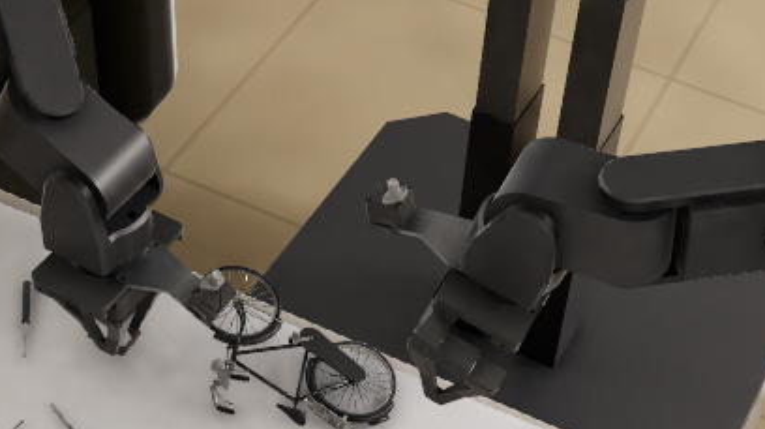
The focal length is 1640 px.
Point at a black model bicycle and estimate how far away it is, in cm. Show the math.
Location: (336, 355)
Opposite edges: (214, 336), (393, 369)
Size in the image = sqrt((393 - 214)^2 + (369 - 336)^2) = 182 px
Physical size ≈ 14.2 cm
Distance = focal length * physical size / size in the image = 1640 * 14.2 / 182 = 128.0 cm
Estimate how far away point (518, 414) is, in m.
1.282
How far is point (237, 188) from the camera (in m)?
2.459
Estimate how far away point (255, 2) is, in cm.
276.7
